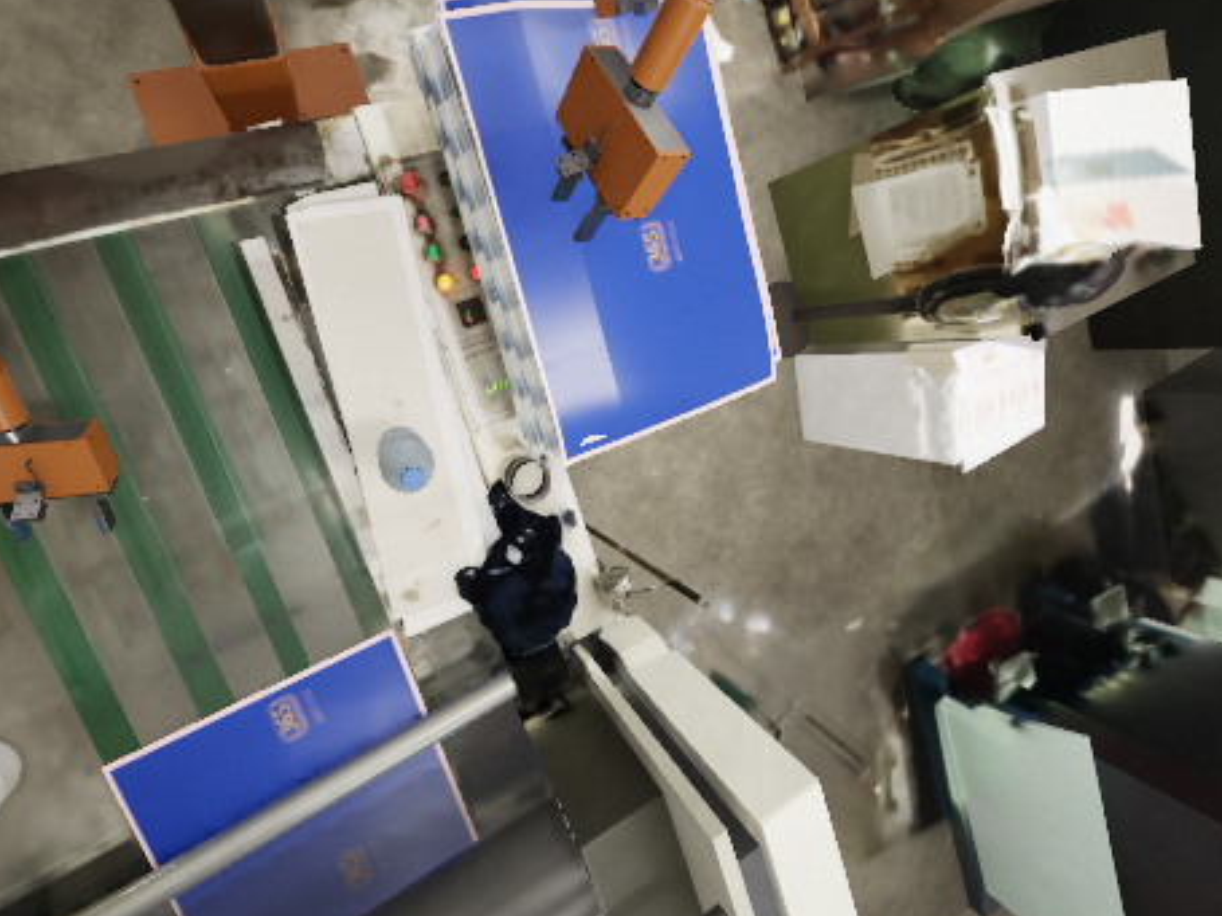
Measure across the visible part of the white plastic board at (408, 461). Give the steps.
Real size ≈ 73.9 cm
Edge pixels: (336, 204), (448, 601)
Apparent size = √((448 − 336)² + (601 − 204)²) = 412 px
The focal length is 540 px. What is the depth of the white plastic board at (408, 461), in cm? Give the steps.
Depth = focal length × real size ÷ apparent size = 540 × 73.9 ÷ 412 = 96.9 cm
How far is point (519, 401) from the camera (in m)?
0.971
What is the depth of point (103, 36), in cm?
154.5
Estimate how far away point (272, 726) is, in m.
0.949
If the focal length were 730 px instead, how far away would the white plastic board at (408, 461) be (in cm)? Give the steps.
Depth = focal length × real size ÷ apparent size = 730 × 73.9 ÷ 412 = 130.9 cm
